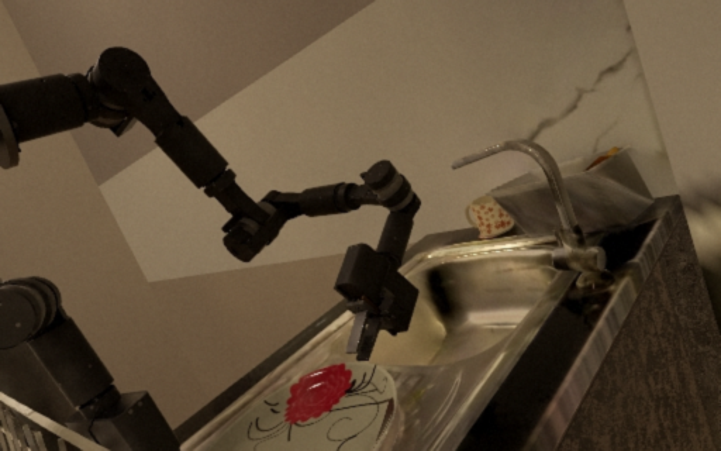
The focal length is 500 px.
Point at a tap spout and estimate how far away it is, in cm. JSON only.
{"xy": [510, 144], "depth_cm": 72.7}
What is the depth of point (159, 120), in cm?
95.5
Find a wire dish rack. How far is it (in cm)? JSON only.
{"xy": [9, 402], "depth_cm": 48.4}
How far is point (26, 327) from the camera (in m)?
0.463
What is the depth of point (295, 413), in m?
0.699
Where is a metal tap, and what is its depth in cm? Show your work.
Location: (596, 269)
Endpoints: (574, 225), (597, 290)
Size in pixels = sqrt((597 - 574)^2 + (290 - 225)^2) = 69 px
Actual size ≈ 9.8 cm
Distance = focal length * actual size / size in pixels = 500 * 9.8 / 69 = 71.0 cm
